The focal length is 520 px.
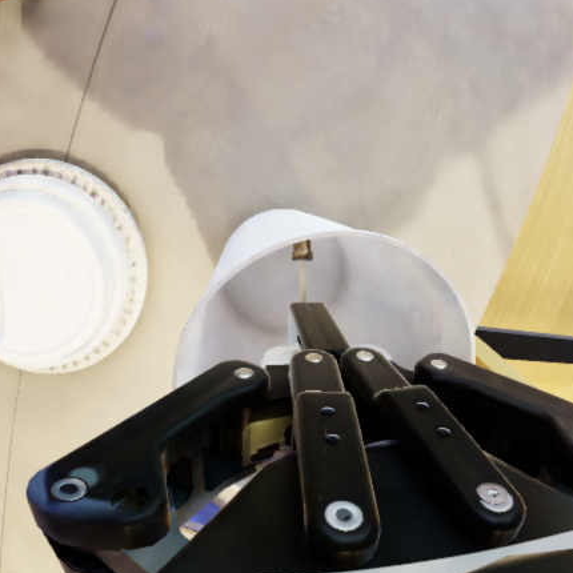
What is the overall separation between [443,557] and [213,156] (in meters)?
0.19

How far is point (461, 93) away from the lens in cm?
22.7

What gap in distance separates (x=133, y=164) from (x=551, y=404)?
0.19 m

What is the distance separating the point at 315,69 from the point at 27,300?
16.1 centimetres

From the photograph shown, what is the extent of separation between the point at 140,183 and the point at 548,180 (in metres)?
1.09

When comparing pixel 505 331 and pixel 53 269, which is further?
pixel 505 331

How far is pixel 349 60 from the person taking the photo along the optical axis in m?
0.21

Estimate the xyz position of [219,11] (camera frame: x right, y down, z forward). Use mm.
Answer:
(-26, -119, 201)

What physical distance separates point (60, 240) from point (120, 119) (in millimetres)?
59

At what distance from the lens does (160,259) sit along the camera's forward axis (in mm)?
231

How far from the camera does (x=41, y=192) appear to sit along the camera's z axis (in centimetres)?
19.7

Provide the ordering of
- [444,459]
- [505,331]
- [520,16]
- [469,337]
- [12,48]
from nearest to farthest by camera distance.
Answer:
[444,459] → [469,337] → [12,48] → [520,16] → [505,331]

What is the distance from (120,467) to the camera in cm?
8.4

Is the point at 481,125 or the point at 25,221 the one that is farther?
the point at 481,125

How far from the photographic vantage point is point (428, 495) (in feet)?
0.27

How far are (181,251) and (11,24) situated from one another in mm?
133

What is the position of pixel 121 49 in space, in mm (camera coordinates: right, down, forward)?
(-68, -103, 199)

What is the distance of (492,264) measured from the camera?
25.7 centimetres

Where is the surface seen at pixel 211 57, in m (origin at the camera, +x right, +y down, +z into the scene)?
(-0.030, -0.099, 0.207)

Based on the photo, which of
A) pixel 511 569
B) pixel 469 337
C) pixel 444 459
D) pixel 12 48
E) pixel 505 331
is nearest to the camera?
pixel 511 569

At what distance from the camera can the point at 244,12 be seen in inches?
7.96

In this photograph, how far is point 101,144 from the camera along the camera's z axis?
211 millimetres

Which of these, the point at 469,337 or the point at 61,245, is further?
the point at 61,245
